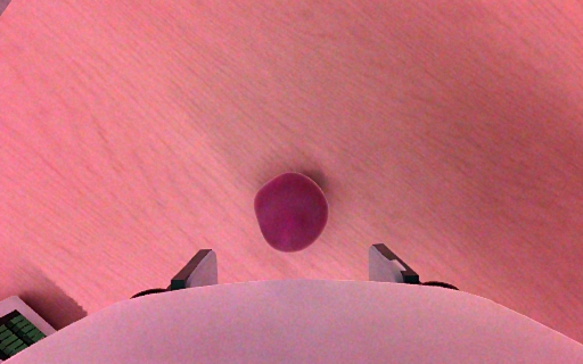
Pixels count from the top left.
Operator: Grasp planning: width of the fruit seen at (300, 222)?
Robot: 2 inches
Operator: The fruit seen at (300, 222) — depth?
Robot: 7 inches
